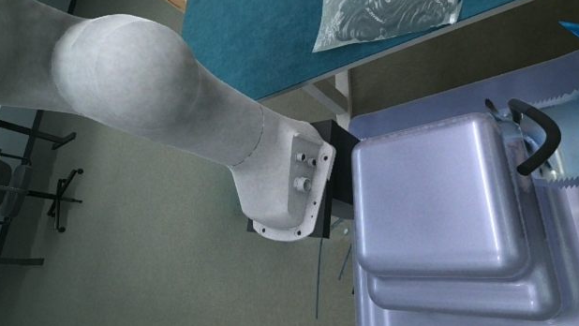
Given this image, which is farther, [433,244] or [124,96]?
[433,244]

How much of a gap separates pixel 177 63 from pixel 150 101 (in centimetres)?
4.1

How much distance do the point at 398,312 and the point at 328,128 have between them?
49.4 centimetres

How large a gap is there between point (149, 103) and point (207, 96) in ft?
0.333

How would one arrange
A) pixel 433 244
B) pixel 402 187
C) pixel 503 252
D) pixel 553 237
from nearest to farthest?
1. pixel 503 252
2. pixel 433 244
3. pixel 402 187
4. pixel 553 237

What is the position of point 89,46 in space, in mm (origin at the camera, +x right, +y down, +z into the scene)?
(-162, -94, 261)

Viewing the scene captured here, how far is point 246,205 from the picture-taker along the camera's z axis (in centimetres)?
54.0

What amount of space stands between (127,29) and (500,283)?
0.496 m

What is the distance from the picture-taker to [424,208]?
1.384 ft

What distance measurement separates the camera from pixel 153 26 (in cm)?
27.4

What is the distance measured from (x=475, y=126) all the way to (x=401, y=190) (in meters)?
0.122

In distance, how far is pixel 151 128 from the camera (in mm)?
297

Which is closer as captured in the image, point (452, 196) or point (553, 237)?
point (452, 196)

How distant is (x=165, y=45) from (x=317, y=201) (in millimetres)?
343

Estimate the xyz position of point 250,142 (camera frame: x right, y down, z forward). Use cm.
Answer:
(-5.5, -2.9, 45.8)

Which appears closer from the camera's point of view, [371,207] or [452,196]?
[452,196]

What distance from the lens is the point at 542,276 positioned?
395mm

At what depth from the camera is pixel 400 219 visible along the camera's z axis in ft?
1.434

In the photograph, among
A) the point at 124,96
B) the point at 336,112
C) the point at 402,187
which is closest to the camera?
the point at 124,96

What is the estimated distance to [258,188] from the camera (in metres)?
0.507

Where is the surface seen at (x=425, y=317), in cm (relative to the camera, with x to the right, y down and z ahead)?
(30.4, 34.3, 72.9)

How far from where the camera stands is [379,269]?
445mm

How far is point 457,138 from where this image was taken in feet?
1.379
